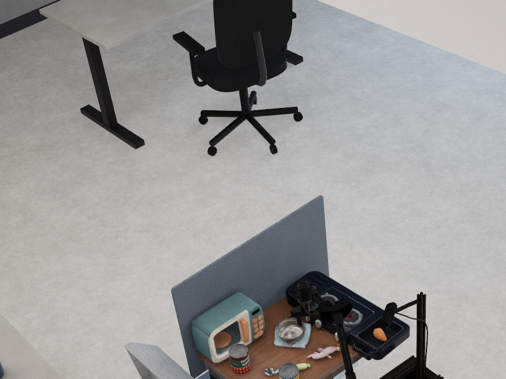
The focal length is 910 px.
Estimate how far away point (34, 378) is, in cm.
319.5
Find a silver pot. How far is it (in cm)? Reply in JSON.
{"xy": [287, 335], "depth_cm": 316.2}
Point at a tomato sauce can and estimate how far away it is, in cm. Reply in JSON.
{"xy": [240, 354], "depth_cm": 303.0}
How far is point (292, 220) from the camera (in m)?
3.182
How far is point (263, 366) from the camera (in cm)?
307.7
